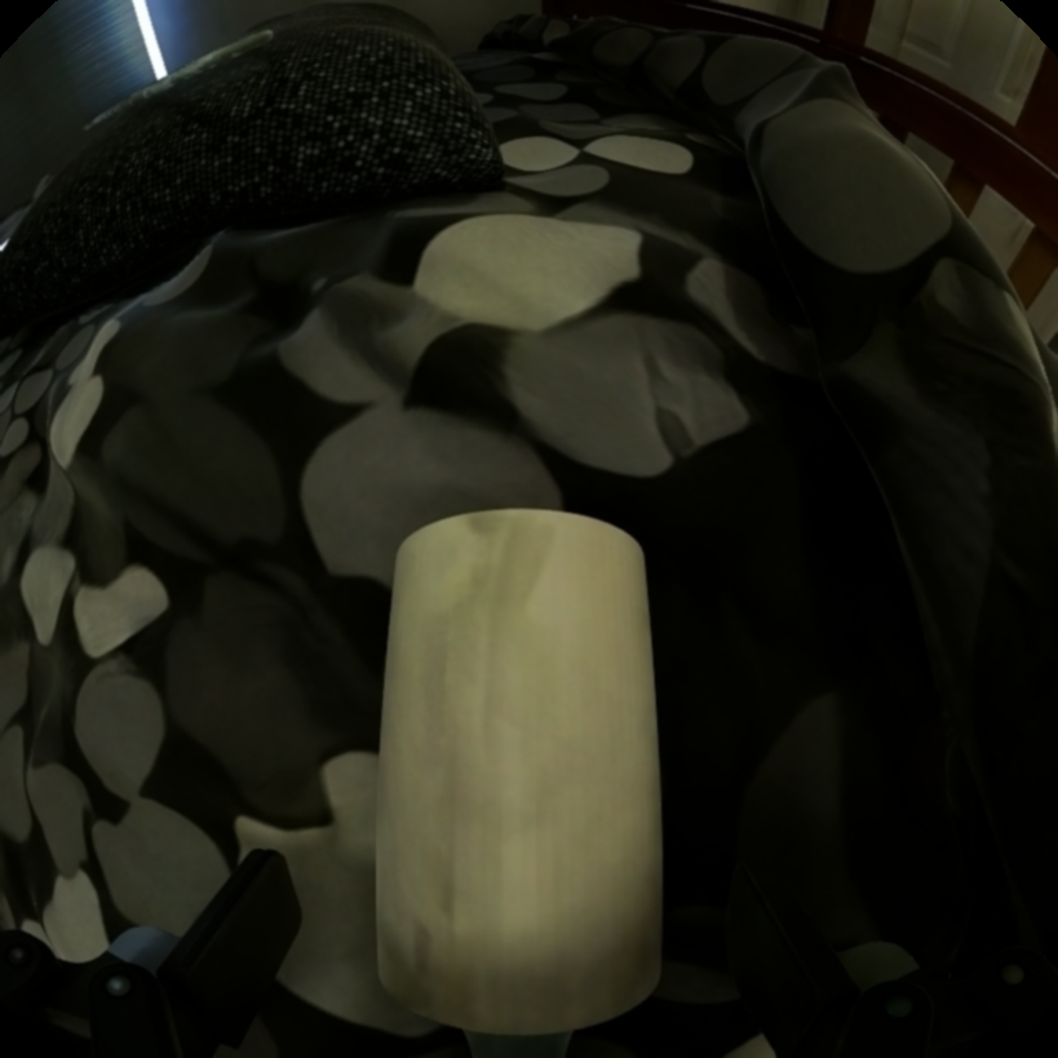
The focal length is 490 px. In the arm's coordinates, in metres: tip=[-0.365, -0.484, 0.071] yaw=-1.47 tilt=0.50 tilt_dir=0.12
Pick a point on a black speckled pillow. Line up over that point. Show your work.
Black speckled pillow: pixel (369, 123)
Where the gripper would land: (514, 853)
Error right in the picture ≈ -0.076 m
Error up in the picture ≈ 0.292 m
Picture right, in the arm's axes = (cos(yaw), sin(yaw)) = (cos(-1.47), sin(-1.47)) = (0.101, -0.995)
Picture up, in the arm's axes = (-sin(yaw), cos(yaw)) = (0.995, 0.101)
Move = error right × picture right + error up × picture up = -0.076 × (0.101, -0.995) + 0.292 × (0.995, 0.101) = (0.283, 0.105) m
New position = tip + move = (-0.365, -0.484) + (0.283, 0.105) = (-0.082, -0.379) m
Length of the move = √(0.283² + 0.105²) = 0.302 m
Lined up already (within 0.02 m)? 0.302 ≥ 0.02, so no
